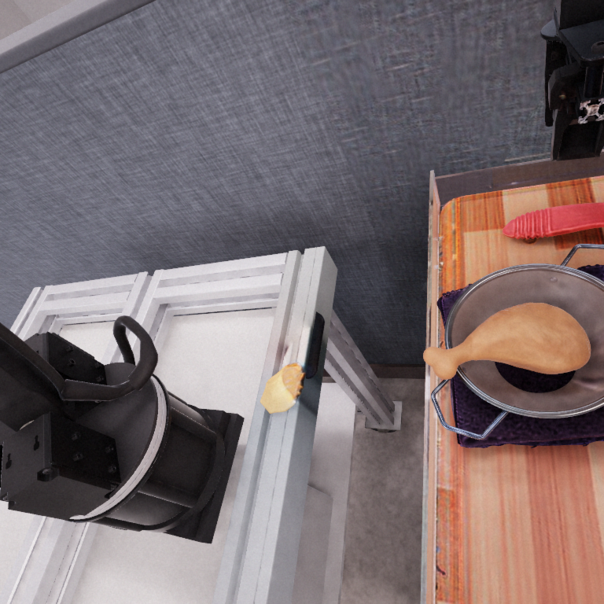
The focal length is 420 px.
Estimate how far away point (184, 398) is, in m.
0.425
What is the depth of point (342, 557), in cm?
57.5
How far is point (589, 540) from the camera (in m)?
0.209
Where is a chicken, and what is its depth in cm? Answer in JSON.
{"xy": [524, 343], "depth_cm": 22.5}
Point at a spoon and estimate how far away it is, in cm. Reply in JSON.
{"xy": [544, 226], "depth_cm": 29.5}
